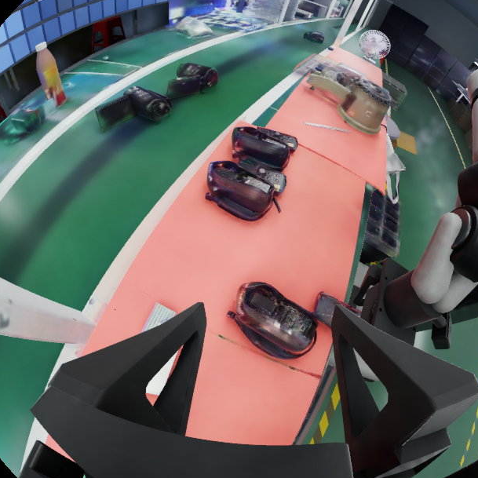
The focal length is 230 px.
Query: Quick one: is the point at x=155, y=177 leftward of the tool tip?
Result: yes
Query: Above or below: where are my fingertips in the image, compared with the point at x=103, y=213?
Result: In the image, the fingertips are below the point at x=103, y=213.
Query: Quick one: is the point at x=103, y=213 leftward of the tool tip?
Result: yes
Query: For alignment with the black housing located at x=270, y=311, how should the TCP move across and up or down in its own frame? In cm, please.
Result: It's 0.2 cm right and 10.7 cm down in the gripper's frame.
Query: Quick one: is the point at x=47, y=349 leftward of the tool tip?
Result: yes
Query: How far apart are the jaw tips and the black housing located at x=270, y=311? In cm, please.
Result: My estimate: 16.5 cm.
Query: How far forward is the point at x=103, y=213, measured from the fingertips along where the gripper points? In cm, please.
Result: Roughly 21.6 cm.
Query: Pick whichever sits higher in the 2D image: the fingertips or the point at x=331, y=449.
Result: The fingertips are higher in the 2D image.
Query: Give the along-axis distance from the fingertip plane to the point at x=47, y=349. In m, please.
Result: It's 0.030 m.
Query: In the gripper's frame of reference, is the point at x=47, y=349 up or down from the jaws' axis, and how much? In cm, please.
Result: The up/down move of the end effector in its own frame that lines it up with the point at x=47, y=349 is 15.1 cm down.
